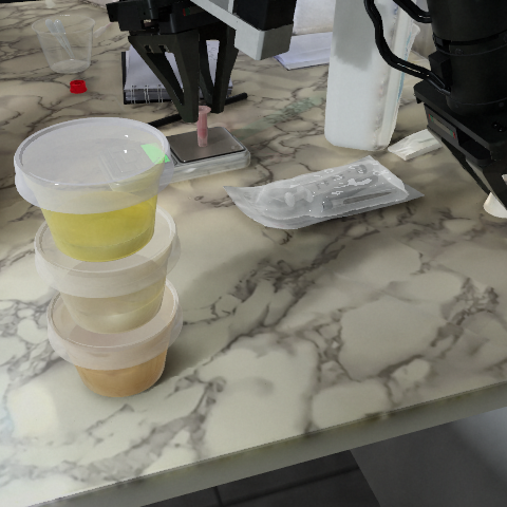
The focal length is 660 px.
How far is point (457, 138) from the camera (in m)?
0.451
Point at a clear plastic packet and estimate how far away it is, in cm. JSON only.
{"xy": [286, 200], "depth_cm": 49.9}
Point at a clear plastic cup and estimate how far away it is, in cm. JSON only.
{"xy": [79, 35], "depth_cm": 72.4}
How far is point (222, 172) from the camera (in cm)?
56.1
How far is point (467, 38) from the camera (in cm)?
39.7
